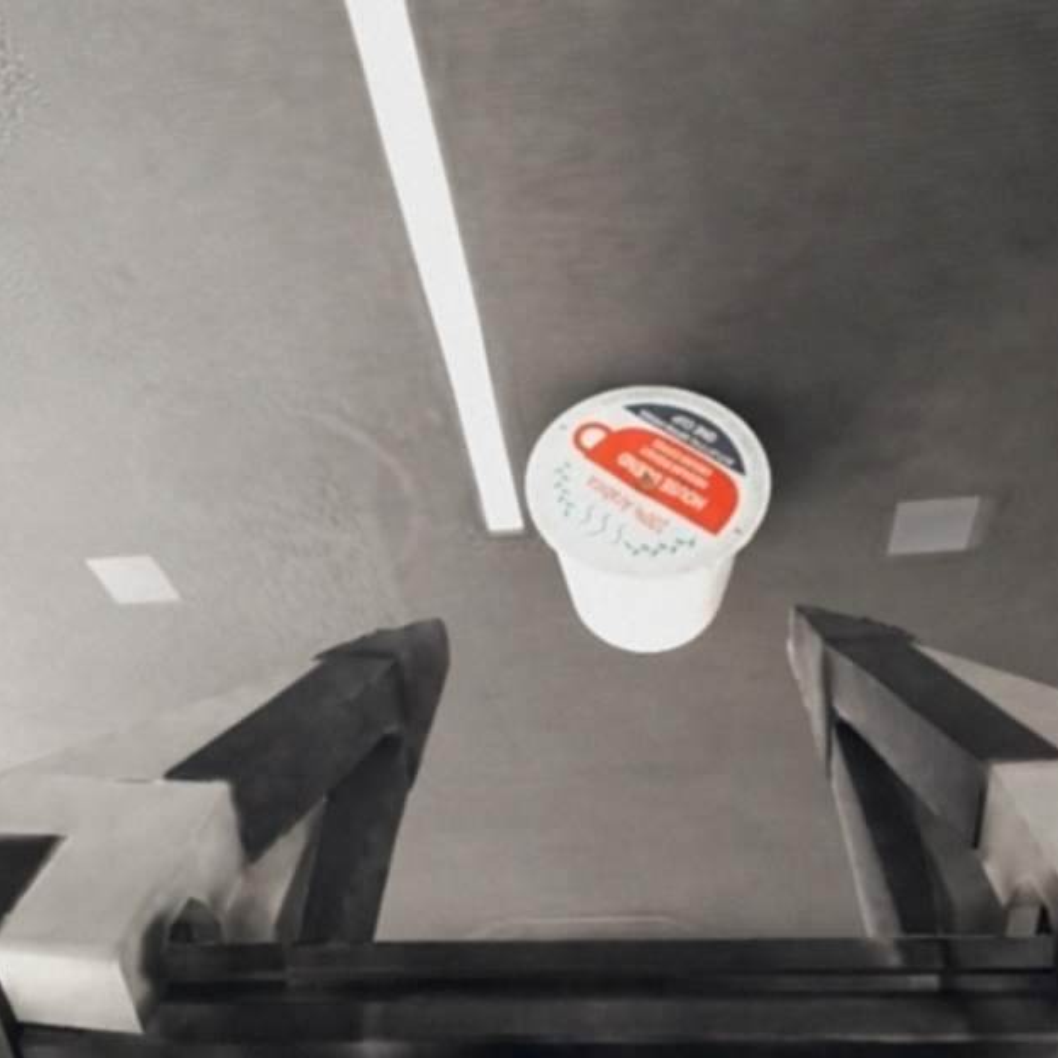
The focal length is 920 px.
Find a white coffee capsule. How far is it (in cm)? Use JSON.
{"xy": [668, 493], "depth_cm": 18.9}
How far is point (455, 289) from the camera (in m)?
0.188
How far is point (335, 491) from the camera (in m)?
0.232
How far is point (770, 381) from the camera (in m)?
0.203
